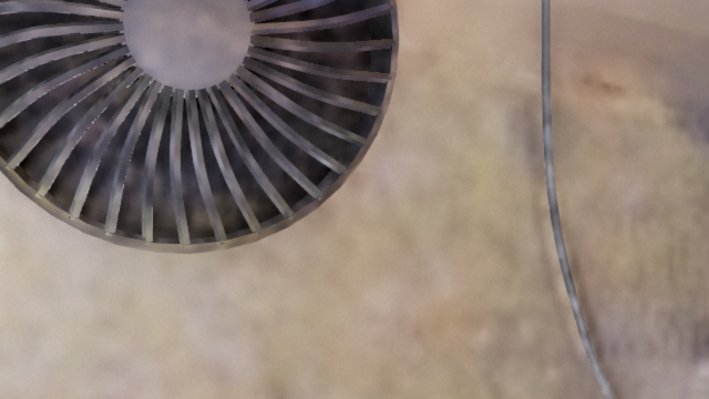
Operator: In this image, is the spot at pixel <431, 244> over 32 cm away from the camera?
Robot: Yes
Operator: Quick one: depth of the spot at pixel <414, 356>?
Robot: Looks like 45.6 cm.
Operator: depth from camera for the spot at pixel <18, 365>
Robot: I'd estimate 39.4 cm.
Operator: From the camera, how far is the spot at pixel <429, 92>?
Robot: Looks like 47.1 cm.
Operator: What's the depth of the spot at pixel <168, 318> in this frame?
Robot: Roughly 41.7 cm from the viewpoint.
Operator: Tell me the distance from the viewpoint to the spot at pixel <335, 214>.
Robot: It's roughly 44.9 cm from the lens.
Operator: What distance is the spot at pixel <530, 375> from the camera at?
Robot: It's roughly 47.7 cm from the lens.
